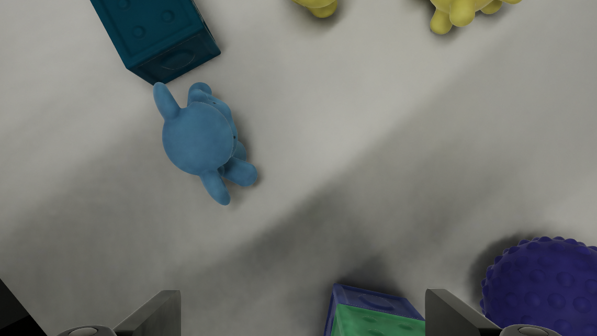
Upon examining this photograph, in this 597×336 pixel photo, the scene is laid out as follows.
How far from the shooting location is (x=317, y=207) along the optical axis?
29.8 cm

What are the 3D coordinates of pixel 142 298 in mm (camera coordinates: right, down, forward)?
(-114, 95, 298)

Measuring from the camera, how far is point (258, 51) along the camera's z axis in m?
0.302

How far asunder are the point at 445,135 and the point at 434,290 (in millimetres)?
198

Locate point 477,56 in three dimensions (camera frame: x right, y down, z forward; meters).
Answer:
(0.130, -0.081, 0.300)

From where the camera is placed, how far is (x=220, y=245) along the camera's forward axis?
0.298 metres

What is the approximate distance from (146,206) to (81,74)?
109 mm

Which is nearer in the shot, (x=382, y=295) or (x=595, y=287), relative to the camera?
(x=595, y=287)

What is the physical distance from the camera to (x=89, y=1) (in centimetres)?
30.4

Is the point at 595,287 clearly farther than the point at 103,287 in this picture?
No

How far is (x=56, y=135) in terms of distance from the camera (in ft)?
0.990

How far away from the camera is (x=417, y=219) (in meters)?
0.297

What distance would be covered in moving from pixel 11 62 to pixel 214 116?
0.194 meters

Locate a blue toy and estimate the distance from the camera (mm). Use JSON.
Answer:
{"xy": [193, 138], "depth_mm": 213}

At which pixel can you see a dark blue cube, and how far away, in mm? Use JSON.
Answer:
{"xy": [151, 49], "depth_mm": 248}

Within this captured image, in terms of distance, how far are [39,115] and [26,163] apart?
36 mm

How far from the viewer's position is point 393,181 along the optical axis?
0.298 meters

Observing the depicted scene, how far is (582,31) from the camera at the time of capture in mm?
299
